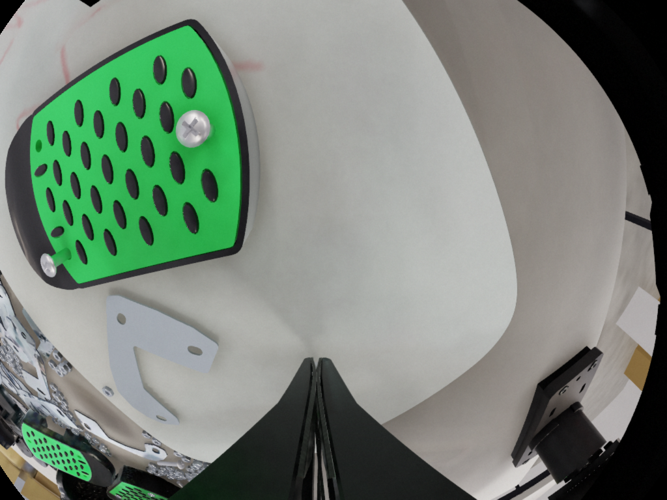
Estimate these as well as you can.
(1) gripper has to go left to reach the long steel bracket at (93,428)? (Y/N)
Solution: Y
(2) Up or down, and how much, to bring the fingers in line with the long steel bracket at (93,428) in the wrist camera picture?
Solution: Target offset 103 mm down.
(3) Along the approach axis only, how far from the fingertips to the long steel bracket at (93,428)?
Solution: The long steel bracket at (93,428): 9 mm.
